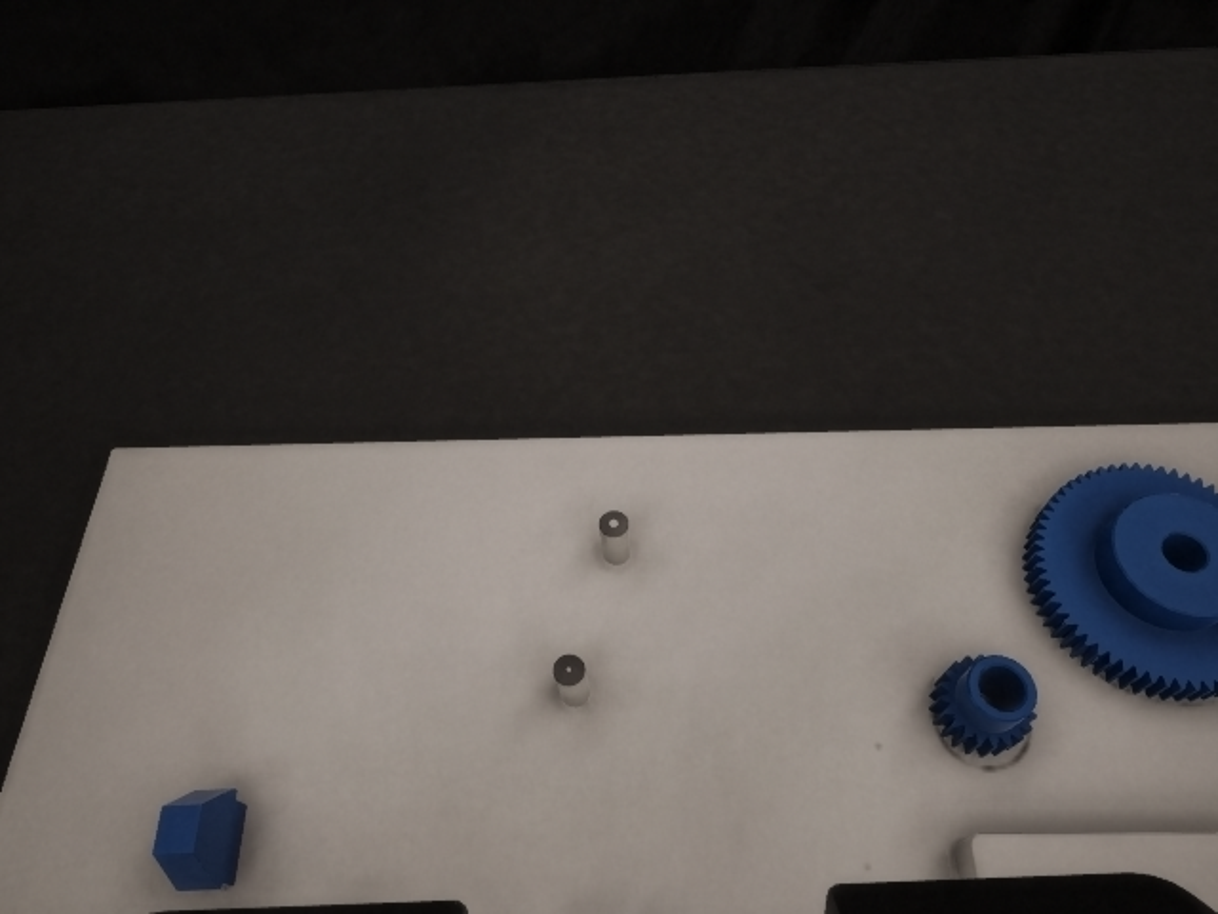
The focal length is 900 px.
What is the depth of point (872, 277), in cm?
30.3
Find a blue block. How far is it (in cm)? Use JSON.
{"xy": [202, 865], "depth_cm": 19.4}
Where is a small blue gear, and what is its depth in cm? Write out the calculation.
Location: (975, 715)
Opposite edges: (931, 706), (1034, 706)
Apparent span = 1034 - 931 = 103 px
Real span ≈ 2.4 cm
Depth = focal length × real span / apparent span = 900 × 2.4 / 103 = 21.0 cm
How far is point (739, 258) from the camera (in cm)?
31.0
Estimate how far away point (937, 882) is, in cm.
4.8
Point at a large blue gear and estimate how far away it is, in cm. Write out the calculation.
Location: (1144, 623)
Opposite edges: (1119, 466), (1119, 688)
Apparent span = 688 - 466 = 222 px
Real span ≈ 5.9 cm
Depth = focal length × real span / apparent span = 900 × 5.9 / 222 = 23.9 cm
